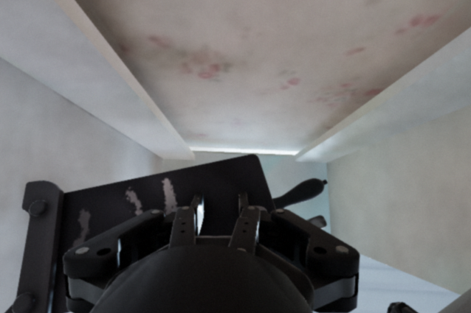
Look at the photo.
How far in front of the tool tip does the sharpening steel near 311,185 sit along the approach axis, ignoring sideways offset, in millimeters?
Estimated 112 millimeters.

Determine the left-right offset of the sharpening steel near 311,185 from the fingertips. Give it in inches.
Probably 5 inches right.

